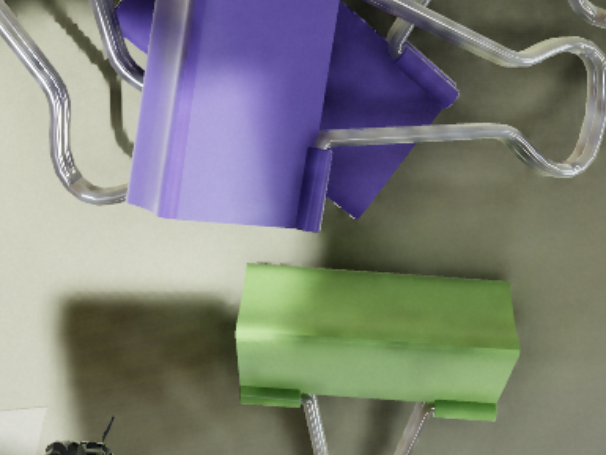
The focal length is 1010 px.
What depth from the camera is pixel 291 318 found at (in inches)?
4.56

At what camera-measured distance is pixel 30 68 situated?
0.314 feet

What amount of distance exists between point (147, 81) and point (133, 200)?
11mm

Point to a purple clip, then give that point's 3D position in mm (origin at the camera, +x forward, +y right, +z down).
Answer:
(211,129), at (84, -8, -8)

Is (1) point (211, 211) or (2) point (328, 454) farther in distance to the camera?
(2) point (328, 454)

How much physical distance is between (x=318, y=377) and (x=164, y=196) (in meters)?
0.047

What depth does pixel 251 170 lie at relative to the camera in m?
0.088

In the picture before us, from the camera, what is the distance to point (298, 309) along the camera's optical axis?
0.118 m

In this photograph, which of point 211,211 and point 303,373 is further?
point 303,373

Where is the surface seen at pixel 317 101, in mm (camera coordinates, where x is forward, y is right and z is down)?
(93, 1, -12)

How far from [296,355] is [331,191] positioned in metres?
0.023

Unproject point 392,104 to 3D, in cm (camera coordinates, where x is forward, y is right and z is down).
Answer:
(10.4, 0.9, -1.3)

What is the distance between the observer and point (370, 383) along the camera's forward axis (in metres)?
0.123

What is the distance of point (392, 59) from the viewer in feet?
0.337

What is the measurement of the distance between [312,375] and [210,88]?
0.049 metres

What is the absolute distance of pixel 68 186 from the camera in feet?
0.324

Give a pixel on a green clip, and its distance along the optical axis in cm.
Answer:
[342, 315], 11.7 cm

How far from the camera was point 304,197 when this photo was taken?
3.63 inches

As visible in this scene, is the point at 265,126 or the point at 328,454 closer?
the point at 265,126
